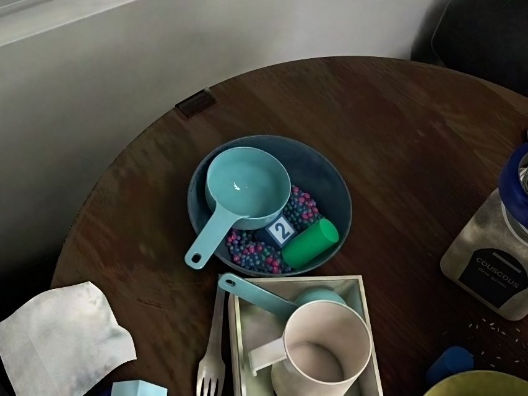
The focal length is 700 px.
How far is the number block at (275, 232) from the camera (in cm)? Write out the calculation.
Physical size ≈ 2.8 cm
Opposite edges: (269, 224), (285, 244)
Size in the image = √((285 − 269)² + (244 − 224)²) = 26 px
Depth = focal length × physical size ÷ size in the image = 700 × 2.8 ÷ 26 = 75.4 cm
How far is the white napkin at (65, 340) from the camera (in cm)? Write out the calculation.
Physical size ≈ 11.8 cm
Opposite edges: (9, 378), (111, 310)
Size in the image = √((111 − 9)² + (378 − 310)²) = 123 px
Depth = focal length × physical size ÷ size in the image = 700 × 11.8 ÷ 123 = 67.2 cm
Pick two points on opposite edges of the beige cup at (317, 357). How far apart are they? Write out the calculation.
Physical size ≈ 7.9 cm
Opposite edges: (286, 323), (346, 390)
Size in the image = √((346 − 286)² + (390 − 323)²) = 90 px
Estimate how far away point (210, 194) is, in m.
0.724
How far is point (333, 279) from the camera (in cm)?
71.0
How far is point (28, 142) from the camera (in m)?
1.396
